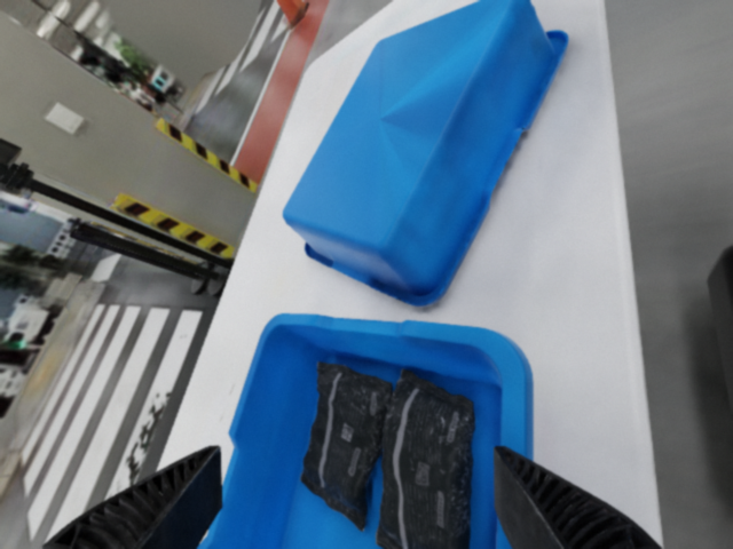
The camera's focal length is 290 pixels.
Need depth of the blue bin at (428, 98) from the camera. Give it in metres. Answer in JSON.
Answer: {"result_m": 0.271}
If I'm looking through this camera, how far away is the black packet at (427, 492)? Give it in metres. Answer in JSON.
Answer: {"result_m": 0.196}
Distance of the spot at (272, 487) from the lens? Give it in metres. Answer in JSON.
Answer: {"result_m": 0.272}
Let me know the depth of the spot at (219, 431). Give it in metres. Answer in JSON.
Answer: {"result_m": 0.402}
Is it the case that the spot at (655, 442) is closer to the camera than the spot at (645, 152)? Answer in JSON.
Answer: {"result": true}
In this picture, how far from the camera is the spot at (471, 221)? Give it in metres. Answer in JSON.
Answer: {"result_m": 0.280}
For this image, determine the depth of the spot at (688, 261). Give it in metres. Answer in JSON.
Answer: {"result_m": 0.733}
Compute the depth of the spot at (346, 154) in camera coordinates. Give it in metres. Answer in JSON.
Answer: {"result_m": 0.321}
